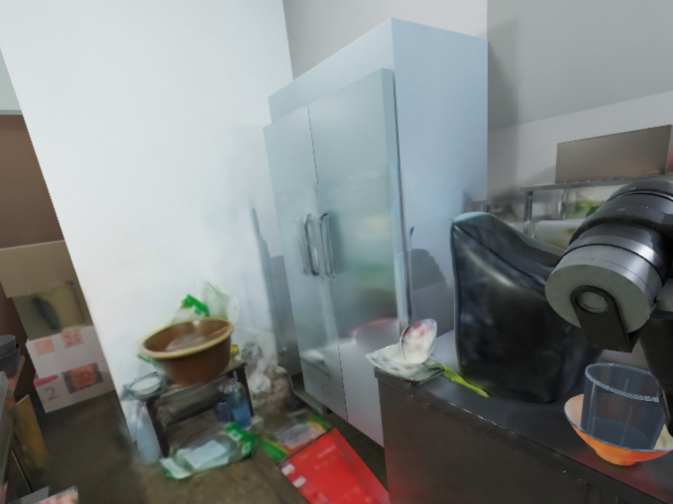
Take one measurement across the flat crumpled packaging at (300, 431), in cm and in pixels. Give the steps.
Physical size ≈ 45.3 cm
Endpoints: (266, 454), (323, 416)
Apparent size = √((323 - 266)² + (454 - 416)²) = 69 px
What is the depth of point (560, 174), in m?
1.171
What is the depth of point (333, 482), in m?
1.863
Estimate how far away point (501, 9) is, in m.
1.423
